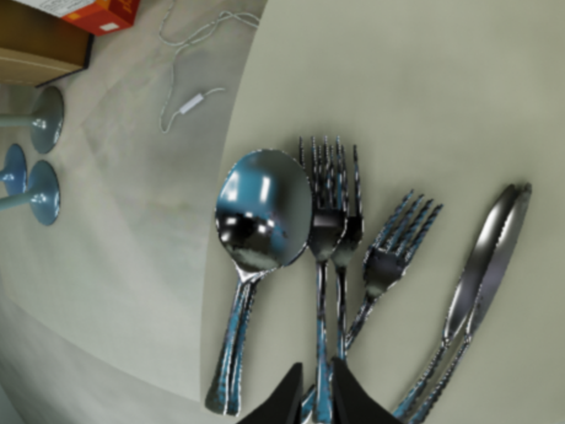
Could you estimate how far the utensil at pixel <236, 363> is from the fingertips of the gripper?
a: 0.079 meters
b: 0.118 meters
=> a
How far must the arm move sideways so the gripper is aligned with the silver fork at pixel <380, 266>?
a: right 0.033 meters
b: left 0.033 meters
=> a
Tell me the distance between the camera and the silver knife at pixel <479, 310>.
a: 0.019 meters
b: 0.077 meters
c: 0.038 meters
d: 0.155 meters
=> d
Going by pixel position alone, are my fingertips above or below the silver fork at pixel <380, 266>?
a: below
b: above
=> a
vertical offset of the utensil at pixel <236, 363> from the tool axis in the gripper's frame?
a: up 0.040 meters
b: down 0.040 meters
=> b
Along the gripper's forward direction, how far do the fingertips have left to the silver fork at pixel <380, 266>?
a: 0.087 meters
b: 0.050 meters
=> b
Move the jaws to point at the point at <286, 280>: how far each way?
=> left 0.018 meters, up 0.015 meters
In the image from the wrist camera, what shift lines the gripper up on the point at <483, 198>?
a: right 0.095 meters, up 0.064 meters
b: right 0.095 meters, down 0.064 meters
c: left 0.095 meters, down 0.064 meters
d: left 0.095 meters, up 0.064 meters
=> a
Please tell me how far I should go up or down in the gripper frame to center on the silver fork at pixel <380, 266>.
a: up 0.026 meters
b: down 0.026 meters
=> a
